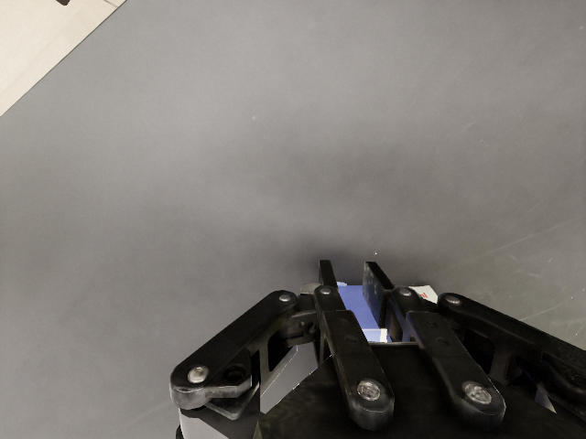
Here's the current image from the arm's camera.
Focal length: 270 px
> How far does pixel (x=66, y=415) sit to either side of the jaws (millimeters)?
246 left
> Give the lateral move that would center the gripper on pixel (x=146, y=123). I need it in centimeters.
12.7 left
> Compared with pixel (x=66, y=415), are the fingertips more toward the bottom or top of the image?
Top.
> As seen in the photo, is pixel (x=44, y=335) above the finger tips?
No.
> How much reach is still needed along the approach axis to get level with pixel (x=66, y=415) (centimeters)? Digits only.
4.5
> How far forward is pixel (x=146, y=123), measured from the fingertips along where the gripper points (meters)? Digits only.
0.026
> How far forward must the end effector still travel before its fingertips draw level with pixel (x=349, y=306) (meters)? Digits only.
0.009
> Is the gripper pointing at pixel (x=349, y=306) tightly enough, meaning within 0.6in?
No.
